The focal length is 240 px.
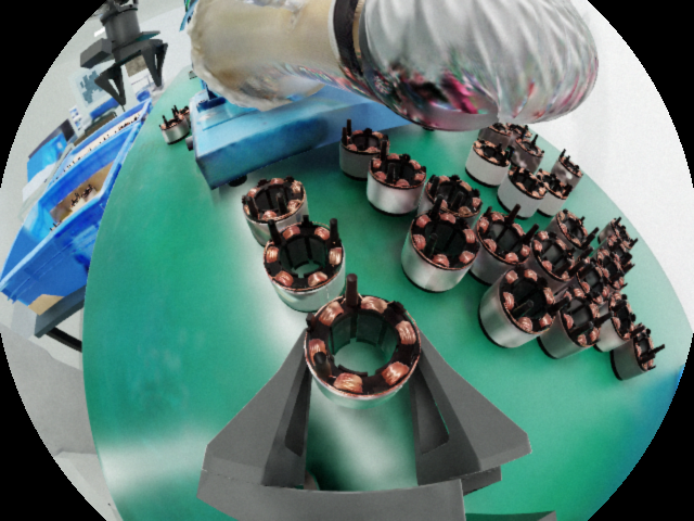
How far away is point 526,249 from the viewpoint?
0.471ft

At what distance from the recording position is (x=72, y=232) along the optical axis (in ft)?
0.80

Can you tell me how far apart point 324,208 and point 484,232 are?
0.13 meters

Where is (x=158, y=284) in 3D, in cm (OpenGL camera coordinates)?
(-16.1, -2.1, -16.5)

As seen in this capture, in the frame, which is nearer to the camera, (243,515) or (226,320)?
(243,515)

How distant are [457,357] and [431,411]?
0.06 m

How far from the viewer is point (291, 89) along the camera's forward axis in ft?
0.66

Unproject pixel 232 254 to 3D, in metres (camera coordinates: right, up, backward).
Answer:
(-0.093, 0.005, -0.183)

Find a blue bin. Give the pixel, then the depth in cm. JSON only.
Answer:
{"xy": [71, 265], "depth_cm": 27.7}

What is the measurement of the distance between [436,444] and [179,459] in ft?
0.51

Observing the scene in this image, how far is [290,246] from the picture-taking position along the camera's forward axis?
15.2cm

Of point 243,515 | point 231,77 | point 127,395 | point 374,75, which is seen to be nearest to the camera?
point 243,515

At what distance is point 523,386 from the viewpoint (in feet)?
0.40

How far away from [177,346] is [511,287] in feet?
0.76

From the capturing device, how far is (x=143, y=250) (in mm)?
186

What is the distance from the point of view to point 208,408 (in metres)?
0.12

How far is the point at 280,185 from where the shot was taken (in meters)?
0.18

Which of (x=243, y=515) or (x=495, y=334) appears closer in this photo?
(x=243, y=515)

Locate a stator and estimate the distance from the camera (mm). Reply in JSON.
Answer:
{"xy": [365, 322], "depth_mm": 114}
